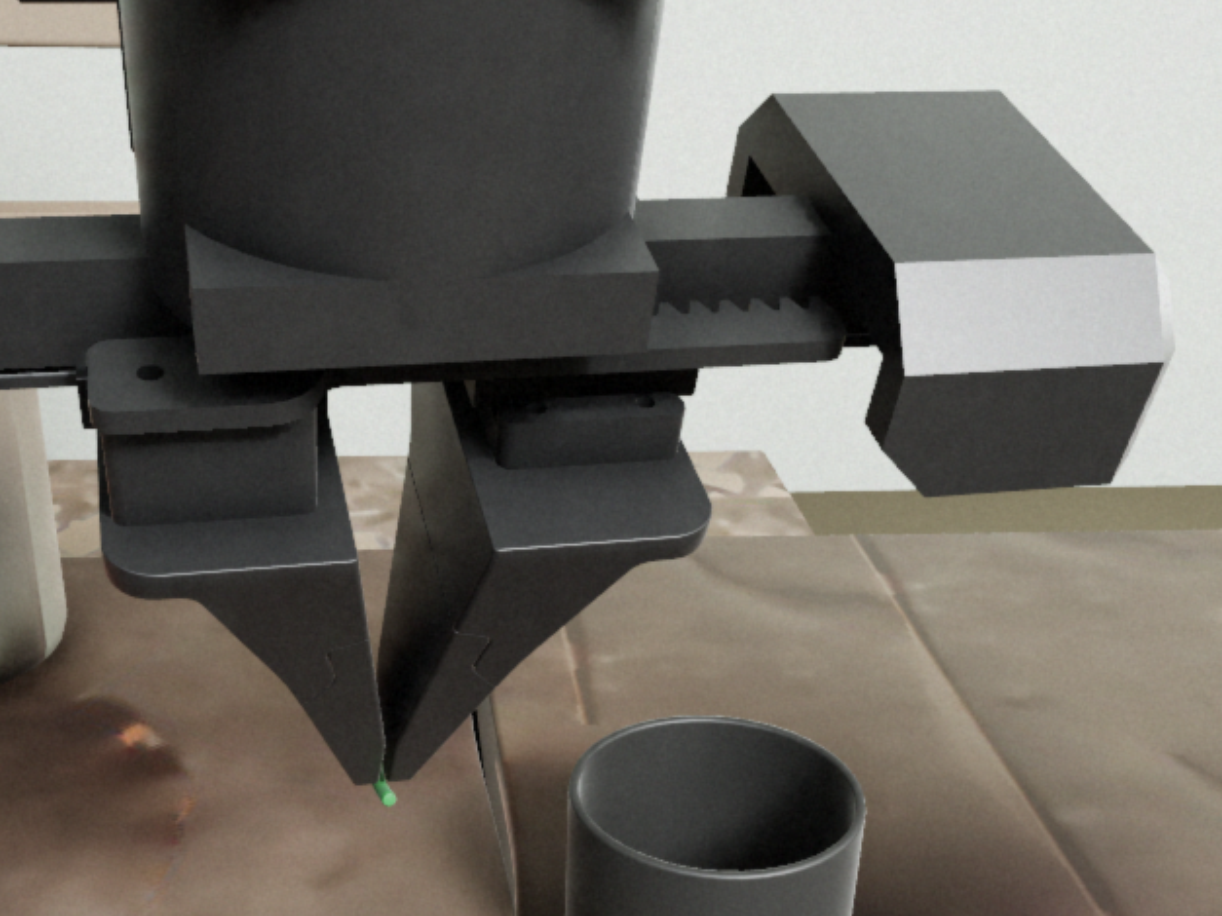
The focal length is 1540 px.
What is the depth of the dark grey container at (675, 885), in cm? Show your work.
Physical size ≈ 5.6 cm
Opposite edges: (565, 873), (853, 903)
Size in pixels = sqrt((853 - 565)^2 + (903 - 873)^2) = 290 px
Distance from the camera = focal length * physical size / size in pixels = 1540 * 5.6 / 290 = 29.7 cm
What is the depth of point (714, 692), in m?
0.425
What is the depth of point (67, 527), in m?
0.588
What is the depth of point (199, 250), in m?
0.157
